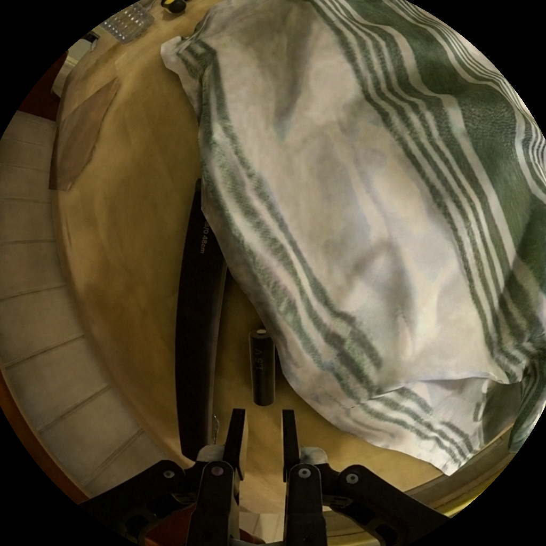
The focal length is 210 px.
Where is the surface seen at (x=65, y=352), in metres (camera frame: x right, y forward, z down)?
(-0.278, 0.166, 0.106)

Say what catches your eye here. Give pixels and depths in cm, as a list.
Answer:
- long black bar [202,343]: 11.0 cm

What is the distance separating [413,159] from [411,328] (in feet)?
0.309

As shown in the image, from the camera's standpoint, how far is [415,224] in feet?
0.300

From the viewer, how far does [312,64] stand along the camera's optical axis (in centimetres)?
6.8

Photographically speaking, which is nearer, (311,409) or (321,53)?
(321,53)

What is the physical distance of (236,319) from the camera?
12.3cm

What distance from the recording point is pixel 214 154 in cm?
7.9

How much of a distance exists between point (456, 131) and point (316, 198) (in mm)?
109

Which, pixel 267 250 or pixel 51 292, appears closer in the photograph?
pixel 267 250

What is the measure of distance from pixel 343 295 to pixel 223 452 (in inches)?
3.80

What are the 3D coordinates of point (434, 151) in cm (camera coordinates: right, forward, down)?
(9.7, 8.4, -7.3)

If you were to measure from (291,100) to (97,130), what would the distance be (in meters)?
0.223

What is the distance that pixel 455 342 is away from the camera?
0.276ft

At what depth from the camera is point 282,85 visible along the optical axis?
0.252ft

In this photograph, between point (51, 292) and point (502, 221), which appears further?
point (51, 292)

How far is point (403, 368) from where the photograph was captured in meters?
0.088

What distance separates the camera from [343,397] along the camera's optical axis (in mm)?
96
